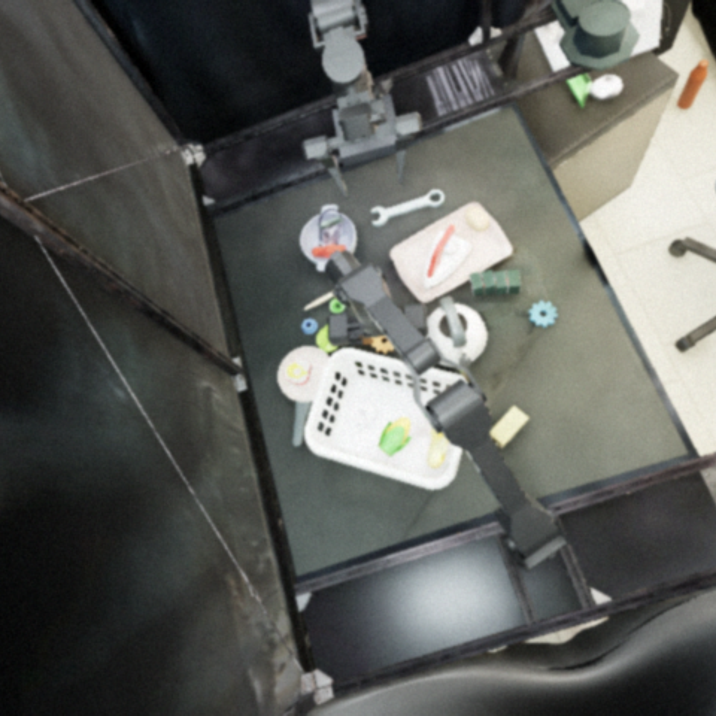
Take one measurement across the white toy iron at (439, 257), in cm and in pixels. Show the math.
Real span ≈ 10.7 cm
Endpoints: (422, 276), (459, 238)
Span in pixels = √((459 - 422)² + (276 - 238)²) = 53 px
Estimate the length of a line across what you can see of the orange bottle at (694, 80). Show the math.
Real span ≈ 18.2 cm
Endpoints: (681, 108), (705, 59)
Span in pixels = √((705 - 681)² + (108 - 59)²) = 55 px
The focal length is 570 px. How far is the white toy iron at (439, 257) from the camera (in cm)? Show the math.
Depth = focal length × real span / span in pixels = 570 × 10.7 / 53 = 115.1 cm
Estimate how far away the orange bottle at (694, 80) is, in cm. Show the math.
Depth = focal length × real span / span in pixels = 570 × 18.2 / 55 = 188.6 cm
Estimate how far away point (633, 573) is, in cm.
93.9
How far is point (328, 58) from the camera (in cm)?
76.5
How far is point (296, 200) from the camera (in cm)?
130.7
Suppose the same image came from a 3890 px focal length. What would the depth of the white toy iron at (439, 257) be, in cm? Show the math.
Depth = focal length × real span / span in pixels = 3890 × 10.7 / 53 = 785.3 cm
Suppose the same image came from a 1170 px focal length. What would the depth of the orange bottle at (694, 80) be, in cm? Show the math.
Depth = focal length × real span / span in pixels = 1170 × 18.2 / 55 = 387.2 cm
